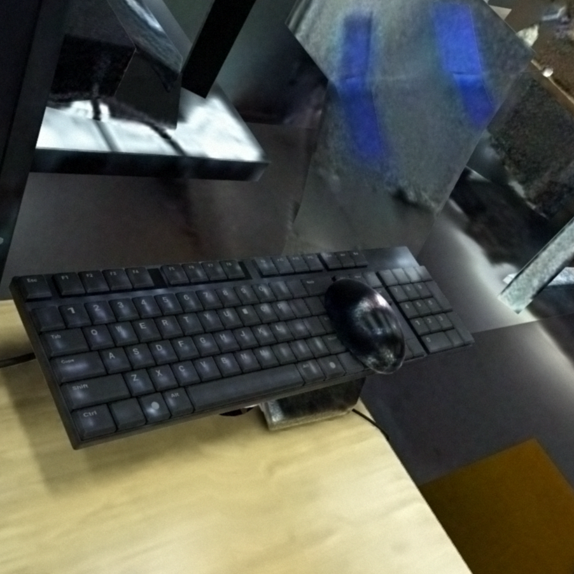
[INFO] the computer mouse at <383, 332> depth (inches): 24.7
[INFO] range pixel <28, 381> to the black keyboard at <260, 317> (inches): 7.1
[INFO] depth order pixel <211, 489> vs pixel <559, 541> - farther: pixel <559, 541>
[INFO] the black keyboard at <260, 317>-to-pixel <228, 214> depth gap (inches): 61.1
